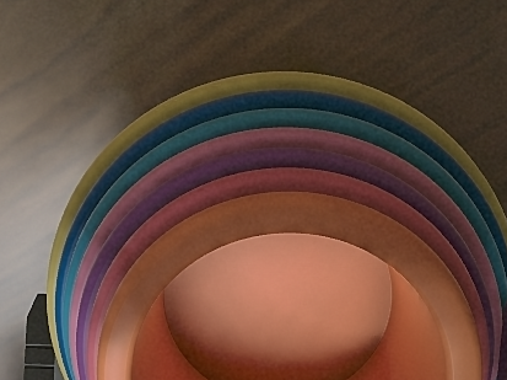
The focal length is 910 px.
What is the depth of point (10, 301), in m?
0.220
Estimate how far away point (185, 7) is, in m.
0.199
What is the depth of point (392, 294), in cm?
17.3
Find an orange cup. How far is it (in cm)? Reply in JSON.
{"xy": [200, 344], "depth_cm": 17.8}
